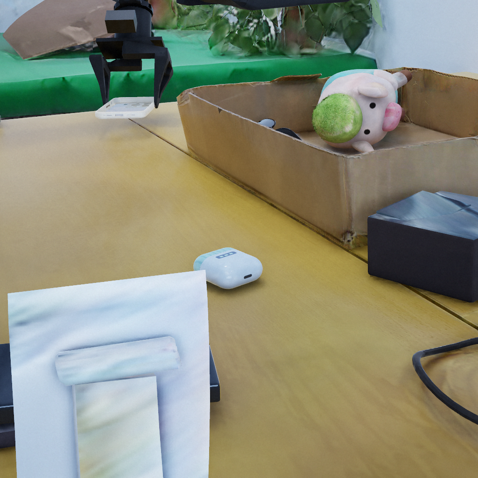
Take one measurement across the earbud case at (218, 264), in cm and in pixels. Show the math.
True size ≈ 4.9 cm
Endpoints: (198, 256), (256, 279)
Size in pixels = √((256 − 198)² + (279 − 256)²) = 62 px
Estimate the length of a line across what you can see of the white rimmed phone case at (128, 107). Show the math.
True size ≈ 8.6 cm
Endpoints: (99, 108), (154, 107)
Size in pixels = √((154 − 99)² + (108 − 107)²) = 55 px
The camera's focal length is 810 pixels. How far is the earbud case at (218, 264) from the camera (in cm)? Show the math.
Distance = focal length × true size / size in pixels = 810 × 4.9 / 62 = 64.0 cm
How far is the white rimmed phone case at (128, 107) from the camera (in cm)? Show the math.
Distance = focal length × true size / size in pixels = 810 × 8.6 / 55 = 126.7 cm
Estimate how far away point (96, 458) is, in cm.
25.4
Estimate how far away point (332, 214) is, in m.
0.717
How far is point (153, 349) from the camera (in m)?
0.256
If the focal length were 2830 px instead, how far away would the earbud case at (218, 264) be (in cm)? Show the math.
Distance = focal length × true size / size in pixels = 2830 × 4.9 / 62 = 223.7 cm
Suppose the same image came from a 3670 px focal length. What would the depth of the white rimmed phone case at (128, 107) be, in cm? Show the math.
Distance = focal length × true size / size in pixels = 3670 × 8.6 / 55 = 573.9 cm
